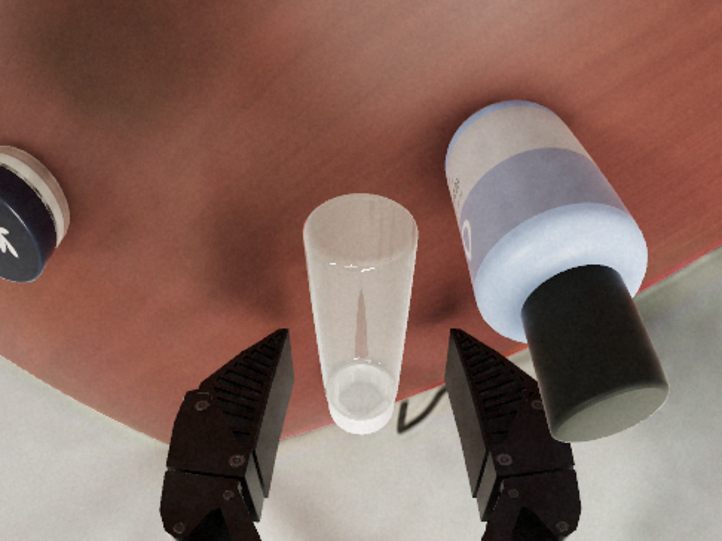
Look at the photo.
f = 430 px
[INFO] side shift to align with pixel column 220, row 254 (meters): left: 0.062
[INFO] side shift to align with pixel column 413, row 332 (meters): right: 0.022
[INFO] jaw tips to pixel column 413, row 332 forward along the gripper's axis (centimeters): 2.5
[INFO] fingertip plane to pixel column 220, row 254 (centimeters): 0.6
